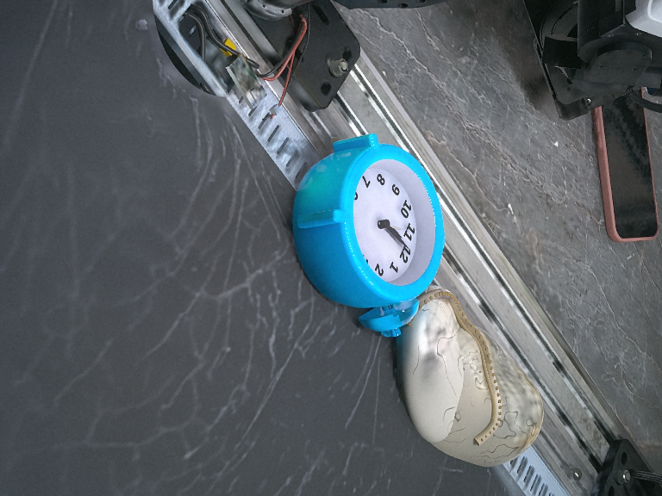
Seen from the camera, the black phone at column 629, row 122 lies at a depth of 1291 millimetres.
Seen from the camera, the blue alarm clock at column 340, row 205 lies at a depth of 939 millimetres.
Seen from the camera, the pink phone case at column 603, row 189 lies at a depth of 1258 millimetres.
Seen from the camera, pixel column 315, row 262 lies at a depth of 958 millimetres.
